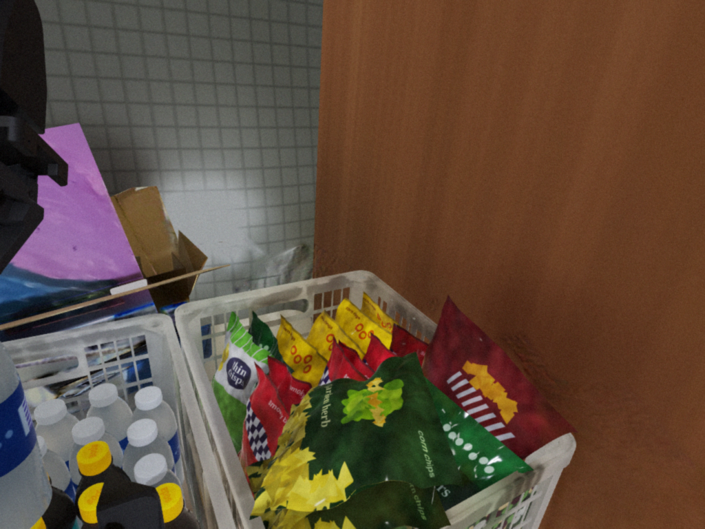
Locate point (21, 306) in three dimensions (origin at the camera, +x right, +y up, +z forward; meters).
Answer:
(-0.465, -0.059, 0.597)

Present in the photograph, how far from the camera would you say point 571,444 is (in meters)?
0.407

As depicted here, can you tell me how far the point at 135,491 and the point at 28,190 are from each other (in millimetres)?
191

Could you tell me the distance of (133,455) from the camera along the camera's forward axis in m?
0.463

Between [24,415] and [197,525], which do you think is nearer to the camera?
[24,415]

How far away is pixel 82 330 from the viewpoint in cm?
50.9

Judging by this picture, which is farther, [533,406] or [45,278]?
[45,278]

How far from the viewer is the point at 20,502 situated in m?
0.261

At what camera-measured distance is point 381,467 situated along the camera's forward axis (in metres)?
0.301

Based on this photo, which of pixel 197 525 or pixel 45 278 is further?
pixel 45 278

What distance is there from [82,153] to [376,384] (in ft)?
2.095

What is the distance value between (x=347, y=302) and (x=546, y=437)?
369mm

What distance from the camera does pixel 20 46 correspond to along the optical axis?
0.245 metres

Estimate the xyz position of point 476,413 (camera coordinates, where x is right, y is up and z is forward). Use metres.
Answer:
(0.127, -0.153, 0.435)

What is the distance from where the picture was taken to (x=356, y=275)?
694 millimetres

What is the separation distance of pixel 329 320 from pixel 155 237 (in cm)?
37.9

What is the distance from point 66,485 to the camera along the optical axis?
46.5cm
